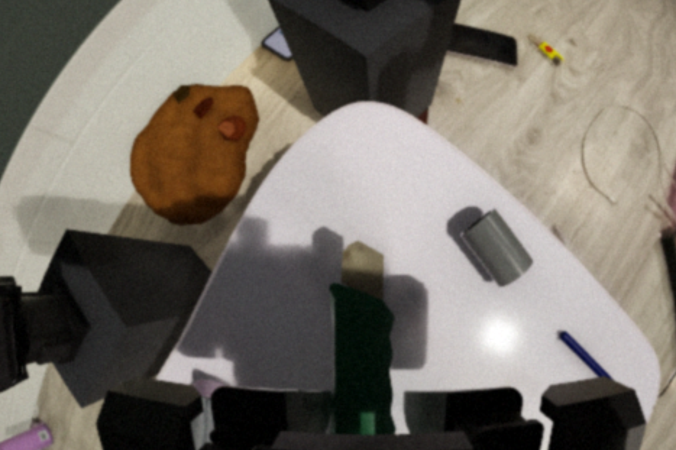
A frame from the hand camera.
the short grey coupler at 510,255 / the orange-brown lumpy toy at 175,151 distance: 46.5 cm.
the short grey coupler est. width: 3.0 cm.
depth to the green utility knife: 16.3 cm.
